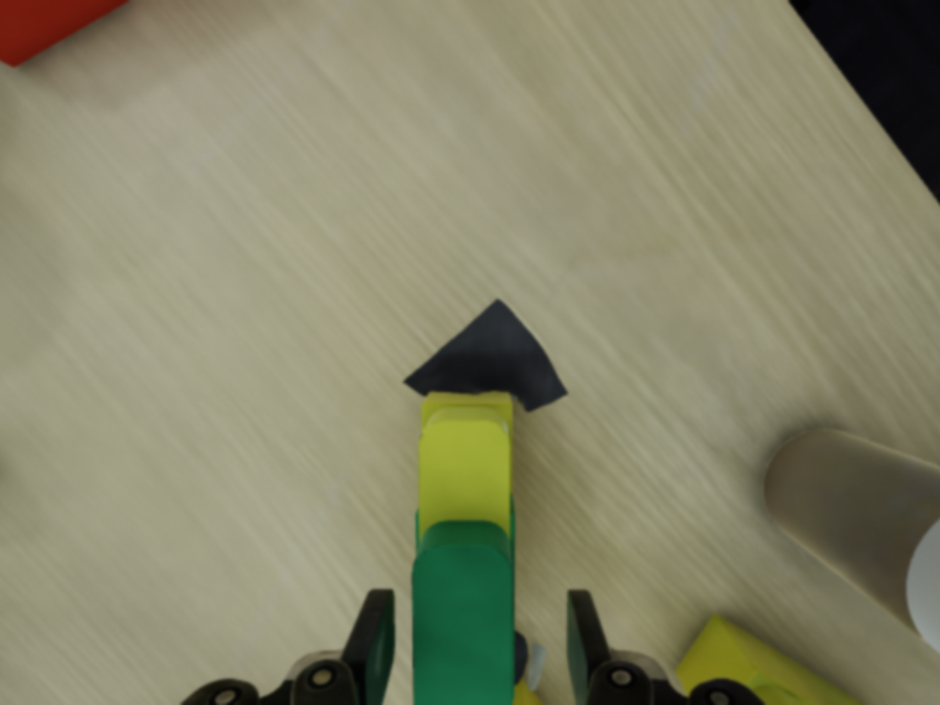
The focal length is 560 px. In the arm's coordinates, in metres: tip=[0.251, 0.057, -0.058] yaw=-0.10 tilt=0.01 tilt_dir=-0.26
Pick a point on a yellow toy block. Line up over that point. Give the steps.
Yellow toy block: pixel (464, 458)
Where the gripper would land: (480, 602)
Gap right in the image ≈ -0.005 m
Gap up in the image ≈ 0.046 m
Image right, in the arm's axes = (cos(yaw), sin(yaw)) = (cos(-0.10), sin(-0.10)) = (0.995, -0.100)
Image up, in the arm's axes = (-sin(yaw), cos(yaw)) = (0.100, 0.995)
Move = gap right · image right + gap up · image up = -0.005 · (0.995, -0.100) + 0.046 · (0.100, 0.995) = (0.000, 0.046) m
Target = tip + move = (0.251, 0.057) + (0.000, 0.046) = (0.251, 0.103) m
Distance to move = √(0.000² + 0.046²) = 0.046 m
Lined up already (within 0.02 m)? 0.046 ≥ 0.02, so no
